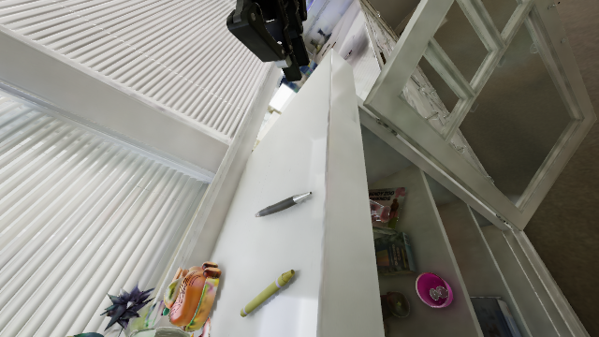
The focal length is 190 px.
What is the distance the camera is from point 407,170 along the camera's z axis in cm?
55.7

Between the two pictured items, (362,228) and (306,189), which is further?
(306,189)

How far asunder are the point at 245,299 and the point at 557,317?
986 mm

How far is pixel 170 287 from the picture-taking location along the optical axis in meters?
0.295

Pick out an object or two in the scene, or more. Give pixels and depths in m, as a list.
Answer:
- pen (292,202): 0.199 m
- magenta cup (423,282): 0.389 m
- white cabinet door (531,101): 0.556 m
- orange toy (192,287): 0.285 m
- yellow crayon (261,300): 0.168 m

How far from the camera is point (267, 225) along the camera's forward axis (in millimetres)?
251

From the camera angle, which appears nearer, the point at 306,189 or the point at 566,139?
the point at 306,189

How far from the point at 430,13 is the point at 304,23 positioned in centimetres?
132.4

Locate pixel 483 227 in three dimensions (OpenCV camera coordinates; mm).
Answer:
(784, 249, 794)

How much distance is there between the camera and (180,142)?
1.862ft

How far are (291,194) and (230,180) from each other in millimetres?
422

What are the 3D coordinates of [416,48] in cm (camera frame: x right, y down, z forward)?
(23.7, -24.3, 37.5)

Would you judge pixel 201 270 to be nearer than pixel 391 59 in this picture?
Yes

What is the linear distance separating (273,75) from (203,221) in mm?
849

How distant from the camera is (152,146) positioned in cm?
51.8

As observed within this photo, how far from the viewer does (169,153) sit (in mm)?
536

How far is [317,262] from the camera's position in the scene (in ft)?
0.452

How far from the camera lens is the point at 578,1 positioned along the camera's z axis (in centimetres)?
95.5
